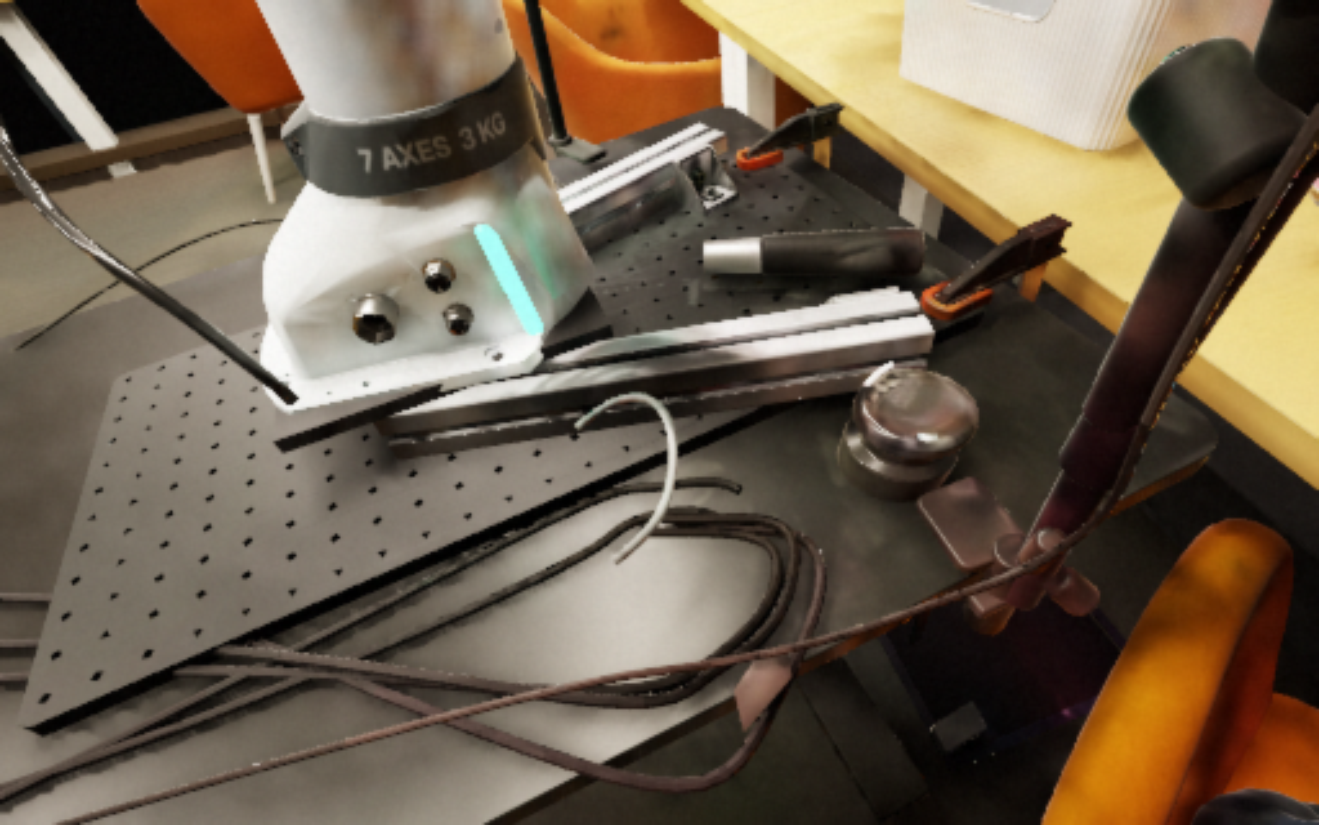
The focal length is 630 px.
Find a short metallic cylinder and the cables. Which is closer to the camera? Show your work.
Short metallic cylinder: at (884, 460), depth ≈ 33.0 cm
Cables: at (477, 687), depth ≈ 29.5 cm
Compare the depths: 29.5 < 33.0
Answer: cables
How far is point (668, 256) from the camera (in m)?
0.515
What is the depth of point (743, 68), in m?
0.981
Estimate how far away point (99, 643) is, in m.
0.340
